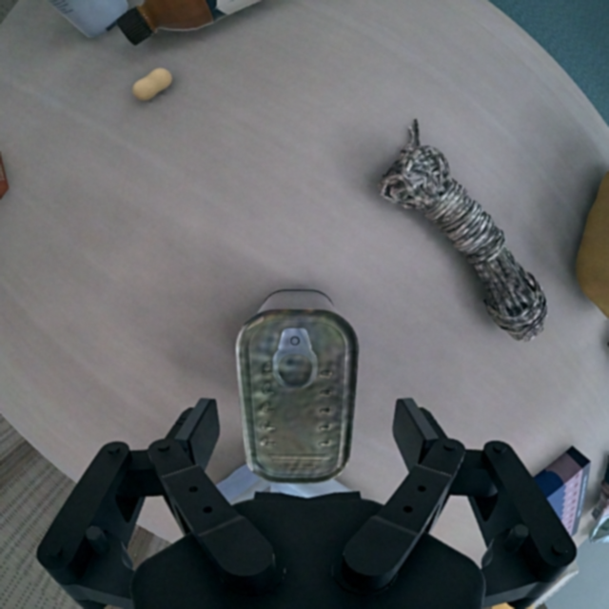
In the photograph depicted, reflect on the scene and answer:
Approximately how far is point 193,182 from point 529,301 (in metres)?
0.257

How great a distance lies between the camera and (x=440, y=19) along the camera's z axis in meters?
0.170

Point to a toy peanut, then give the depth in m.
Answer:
(155, 83), 0.165 m

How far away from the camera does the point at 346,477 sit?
0.247 m

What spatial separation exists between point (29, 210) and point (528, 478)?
379 millimetres

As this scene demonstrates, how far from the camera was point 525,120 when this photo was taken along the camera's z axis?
0.189 m

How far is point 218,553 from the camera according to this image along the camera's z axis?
4.7cm

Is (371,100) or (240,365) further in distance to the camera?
(371,100)

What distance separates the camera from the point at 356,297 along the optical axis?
217 millimetres

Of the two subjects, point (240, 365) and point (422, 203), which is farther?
point (422, 203)

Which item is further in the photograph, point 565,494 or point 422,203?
point 565,494

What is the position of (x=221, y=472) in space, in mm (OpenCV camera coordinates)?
(-76, 153, 245)

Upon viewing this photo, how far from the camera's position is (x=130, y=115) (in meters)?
0.186

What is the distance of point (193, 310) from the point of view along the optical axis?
0.216 m

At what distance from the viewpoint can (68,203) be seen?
197mm

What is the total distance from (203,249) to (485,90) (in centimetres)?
26.8

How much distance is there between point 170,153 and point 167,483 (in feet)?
0.696

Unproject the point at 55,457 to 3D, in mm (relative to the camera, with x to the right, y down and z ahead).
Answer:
(-292, 179, 246)
